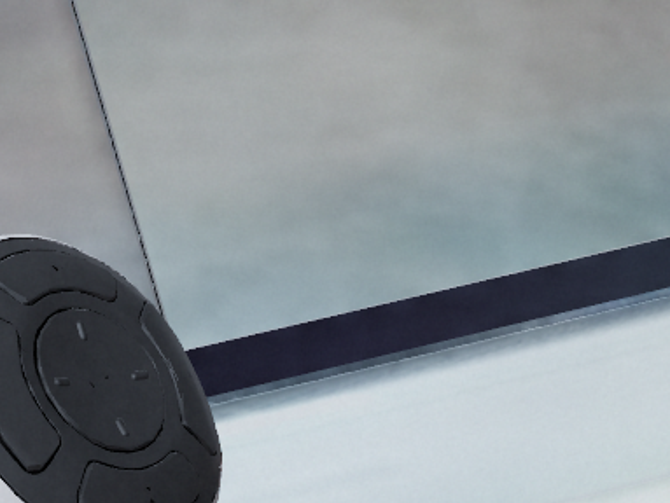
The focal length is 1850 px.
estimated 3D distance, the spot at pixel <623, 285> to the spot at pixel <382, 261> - 39.8 centimeters
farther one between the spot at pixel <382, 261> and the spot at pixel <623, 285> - the spot at pixel <623, 285>
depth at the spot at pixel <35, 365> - 35.8 centimeters
